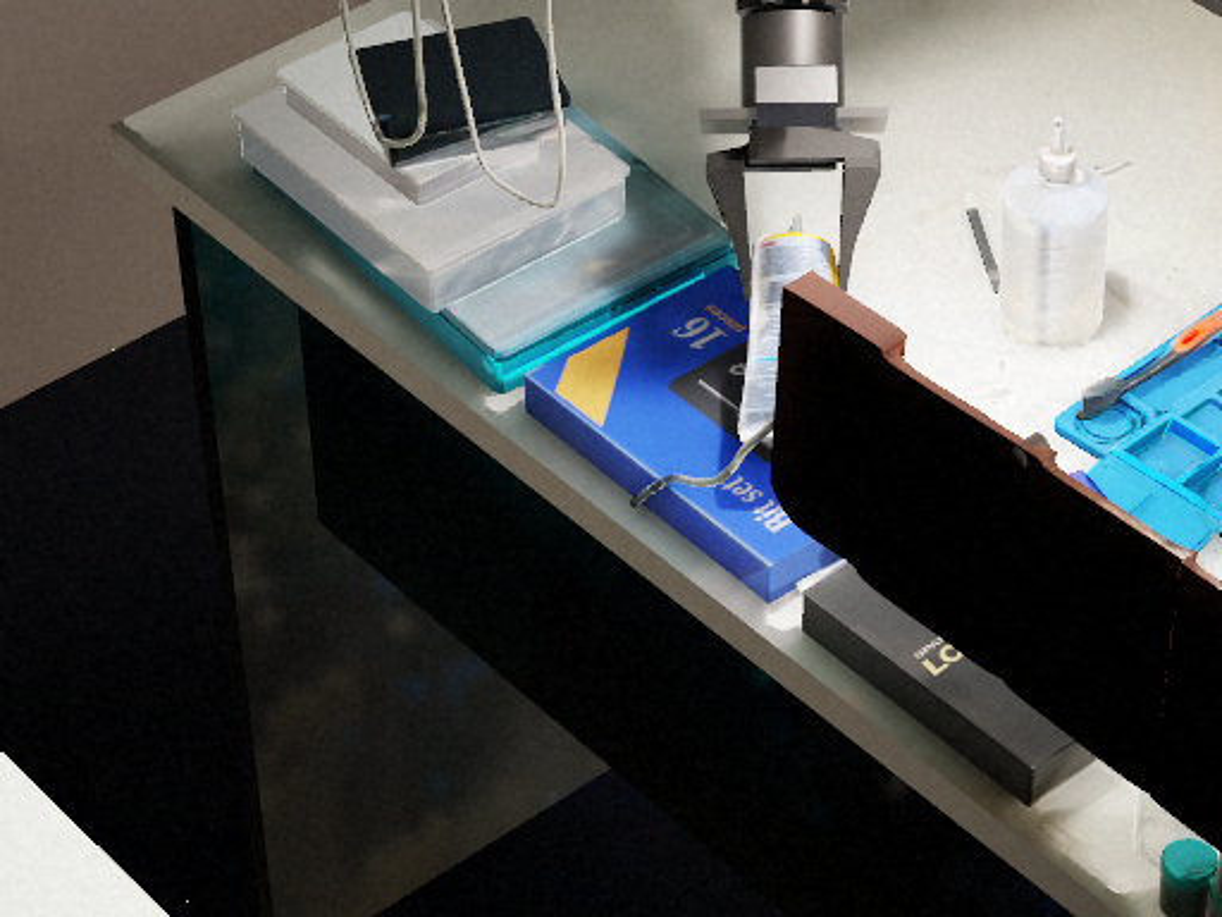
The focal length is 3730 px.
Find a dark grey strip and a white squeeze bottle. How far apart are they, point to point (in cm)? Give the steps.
Dark grey strip: pixel (994, 271), depth ≈ 216.6 cm
White squeeze bottle: pixel (1032, 294), depth ≈ 209.1 cm
Gap in the image plane ≈ 2.2 cm
Depth gap = 216.6 − 209.1 = 7.5 cm
Total distance = √(gap in the image plane² + depth gap²) = √(2.2² + 7.5²) = 7.8 cm
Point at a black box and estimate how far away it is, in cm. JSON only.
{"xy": [994, 767], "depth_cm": 185.5}
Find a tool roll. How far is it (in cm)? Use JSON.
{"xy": [1082, 571], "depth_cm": 170.7}
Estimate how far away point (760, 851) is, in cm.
225.3
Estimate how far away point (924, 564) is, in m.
1.809
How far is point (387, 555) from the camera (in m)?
2.478
